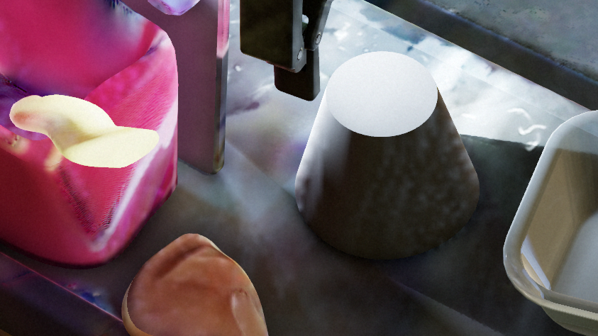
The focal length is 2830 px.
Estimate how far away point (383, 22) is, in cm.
154.5
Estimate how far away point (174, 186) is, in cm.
146.5
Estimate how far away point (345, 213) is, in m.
1.422
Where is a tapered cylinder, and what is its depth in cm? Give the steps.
Position in the image: (391, 161)
Edges: (334, 73), (416, 254)
Apparent span = √((416 - 334)² + (254 - 73)²) = 199 px
Physical span ≈ 10.2 cm
Depth = focal length × physical span / apparent span = 2830 × 10.2 / 199 = 145.1 cm
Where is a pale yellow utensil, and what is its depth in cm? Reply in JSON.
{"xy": [111, 142], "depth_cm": 128.2}
